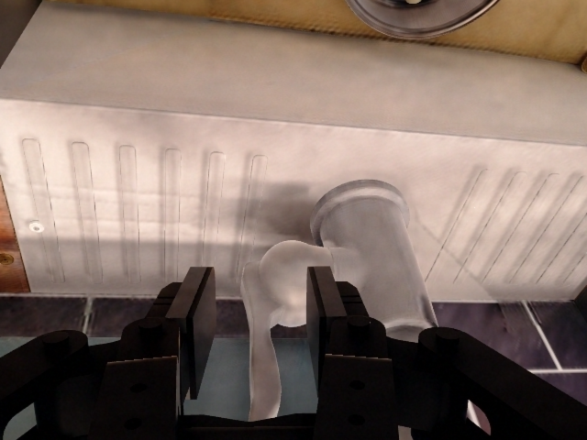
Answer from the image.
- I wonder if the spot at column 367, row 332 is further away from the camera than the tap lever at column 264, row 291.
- no
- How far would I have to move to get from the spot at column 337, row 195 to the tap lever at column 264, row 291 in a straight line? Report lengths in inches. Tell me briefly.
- About 2 in, straight-line.
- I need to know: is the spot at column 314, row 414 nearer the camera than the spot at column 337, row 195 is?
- yes
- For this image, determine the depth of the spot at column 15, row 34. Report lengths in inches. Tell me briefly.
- Roughly 9 in from the viewpoint.
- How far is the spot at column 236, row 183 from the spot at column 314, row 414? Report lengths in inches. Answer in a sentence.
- It's about 6 in.
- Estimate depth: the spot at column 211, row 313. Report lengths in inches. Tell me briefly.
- Depth: 6 in.
